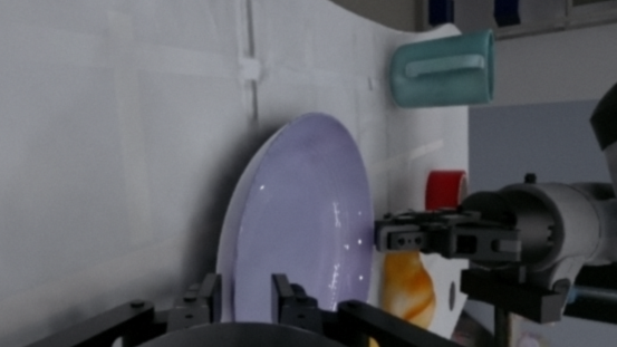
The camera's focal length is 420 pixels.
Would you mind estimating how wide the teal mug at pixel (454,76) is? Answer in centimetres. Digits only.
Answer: 7.3
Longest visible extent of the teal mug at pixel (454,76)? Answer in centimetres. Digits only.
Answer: 12.2
